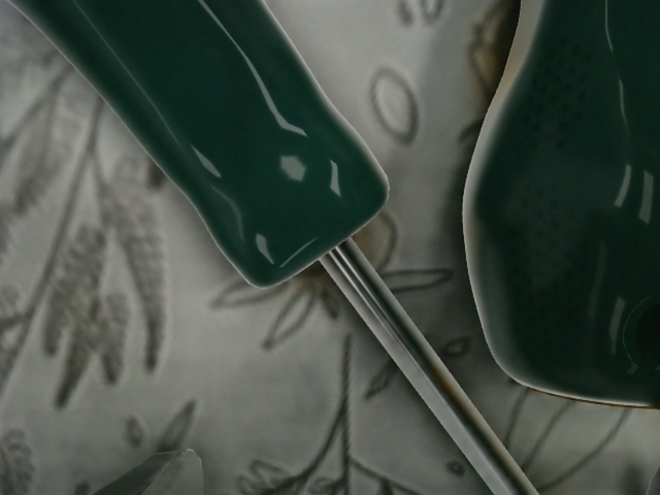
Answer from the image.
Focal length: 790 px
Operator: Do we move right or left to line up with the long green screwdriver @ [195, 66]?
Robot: Left.
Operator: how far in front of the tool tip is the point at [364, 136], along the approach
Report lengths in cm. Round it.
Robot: 3 cm.
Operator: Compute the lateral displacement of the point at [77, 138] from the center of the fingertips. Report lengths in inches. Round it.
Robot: 2 in left.
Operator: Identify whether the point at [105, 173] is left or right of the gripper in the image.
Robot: Left.
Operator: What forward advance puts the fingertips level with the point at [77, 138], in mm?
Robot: 31 mm.
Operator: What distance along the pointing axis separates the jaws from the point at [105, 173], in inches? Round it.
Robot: 1 in.
